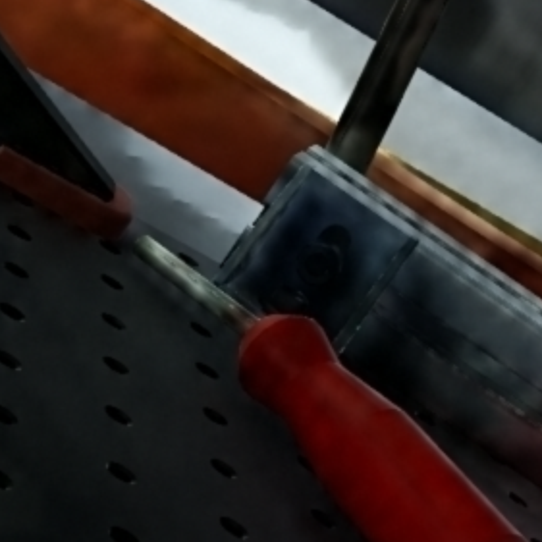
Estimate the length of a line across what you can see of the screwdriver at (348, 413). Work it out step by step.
Actual size ≈ 2.1 cm
Edge pixels: (305, 455), (374, 389)
Size in the image = sqrt((374 - 305)^2 + (455 - 389)^2) = 95 px
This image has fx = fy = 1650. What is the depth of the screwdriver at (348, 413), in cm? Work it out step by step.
Depth = focal length * actual size / size in the image = 1650 * 2.1 / 95 = 36.5 cm
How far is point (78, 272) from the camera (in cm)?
39.9
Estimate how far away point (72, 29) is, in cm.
76.2
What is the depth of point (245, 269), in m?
0.464
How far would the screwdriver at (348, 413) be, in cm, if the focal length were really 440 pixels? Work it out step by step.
Depth = focal length * actual size / size in the image = 440 * 2.1 / 95 = 9.7 cm
